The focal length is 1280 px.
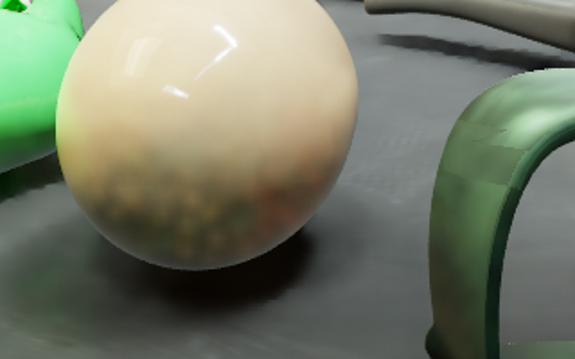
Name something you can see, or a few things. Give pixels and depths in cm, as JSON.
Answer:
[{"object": "egg", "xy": [185, 74], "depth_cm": 16.6}]

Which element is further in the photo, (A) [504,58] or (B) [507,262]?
(A) [504,58]

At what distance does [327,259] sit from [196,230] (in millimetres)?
35

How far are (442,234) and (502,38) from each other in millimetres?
287

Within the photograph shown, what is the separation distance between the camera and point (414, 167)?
0.833ft

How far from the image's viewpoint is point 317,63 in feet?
0.589

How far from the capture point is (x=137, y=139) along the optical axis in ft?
0.540

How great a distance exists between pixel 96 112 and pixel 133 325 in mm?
29

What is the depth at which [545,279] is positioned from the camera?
0.629ft

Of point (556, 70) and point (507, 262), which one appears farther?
point (507, 262)

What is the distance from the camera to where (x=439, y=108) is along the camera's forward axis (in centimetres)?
30.9

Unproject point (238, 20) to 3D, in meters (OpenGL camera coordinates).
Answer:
(-0.007, 0.022, -0.174)

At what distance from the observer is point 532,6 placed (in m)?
0.356

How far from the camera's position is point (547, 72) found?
148mm

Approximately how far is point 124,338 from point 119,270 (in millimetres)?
26

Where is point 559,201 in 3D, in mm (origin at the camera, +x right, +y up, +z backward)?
(50, -4, -233)

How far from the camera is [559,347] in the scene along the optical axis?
16.0cm
